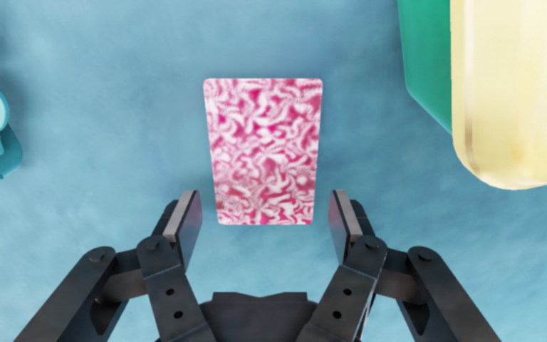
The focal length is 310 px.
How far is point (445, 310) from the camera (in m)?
0.093
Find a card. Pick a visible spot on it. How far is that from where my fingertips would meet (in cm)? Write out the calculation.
Where the fingertips would meet: at (265, 203), depth: about 16.3 cm
Card: at (283, 128), depth: about 15.3 cm
Ahead = object depth - fingertip depth = 15.3 - 16.3 = -1.0 cm
Right of the fingertips: about 0.9 cm
Down from the fingertips: about -3.9 cm
Straight-line distance = sqrt(ahead^2 + right^2 + down^2) = sqrt((-1.0)^2 + 0.9^2 + (-3.9)^2) = 4.1 cm
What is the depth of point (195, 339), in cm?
7.7
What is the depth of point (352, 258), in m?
0.112
